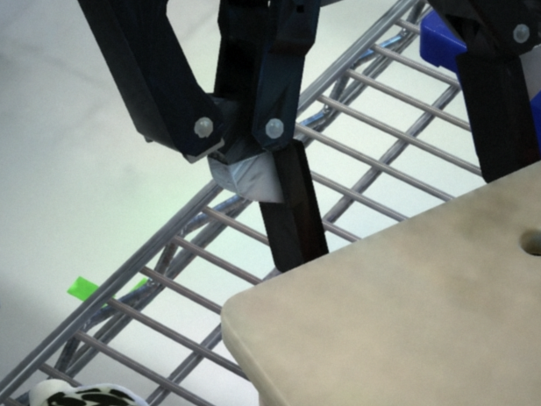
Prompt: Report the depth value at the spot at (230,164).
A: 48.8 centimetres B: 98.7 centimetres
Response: A: 48.8 centimetres

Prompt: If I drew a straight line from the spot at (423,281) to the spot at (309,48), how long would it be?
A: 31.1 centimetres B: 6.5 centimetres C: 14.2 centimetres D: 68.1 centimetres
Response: B: 6.5 centimetres

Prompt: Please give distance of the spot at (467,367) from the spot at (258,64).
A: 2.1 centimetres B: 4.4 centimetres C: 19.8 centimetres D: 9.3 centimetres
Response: D: 9.3 centimetres

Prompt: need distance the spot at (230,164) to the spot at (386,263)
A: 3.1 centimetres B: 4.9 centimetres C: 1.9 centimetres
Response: B: 4.9 centimetres

